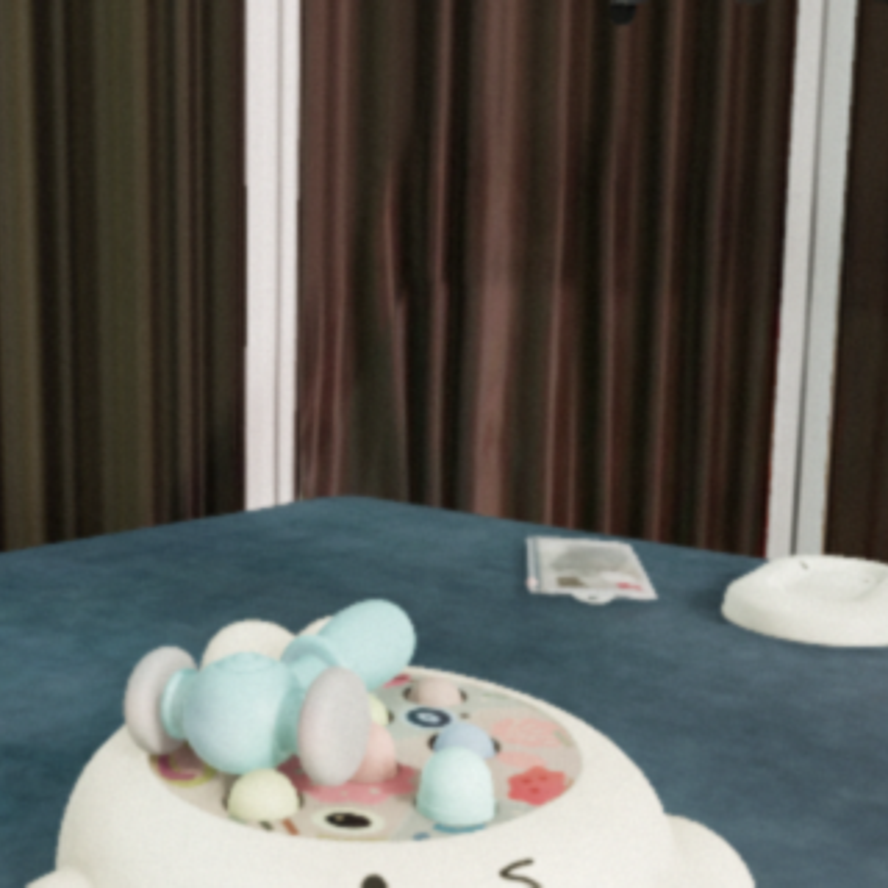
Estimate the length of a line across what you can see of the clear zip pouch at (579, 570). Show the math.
Actual span ~ 8.6 cm
Edges: (527, 570), (643, 570)
Span in pixels = 643 - 527 = 116 px
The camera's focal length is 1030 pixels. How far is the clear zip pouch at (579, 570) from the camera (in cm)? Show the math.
Distance from the camera = focal length * actual span / span in pixels = 1030 * 8.6 / 116 = 76.4 cm
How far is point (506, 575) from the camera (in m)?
0.766
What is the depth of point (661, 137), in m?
0.961
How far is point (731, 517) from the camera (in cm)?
98.3
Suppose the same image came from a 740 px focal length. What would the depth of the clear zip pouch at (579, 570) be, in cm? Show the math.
Distance from the camera = focal length * actual span / span in pixels = 740 * 8.6 / 116 = 54.9 cm
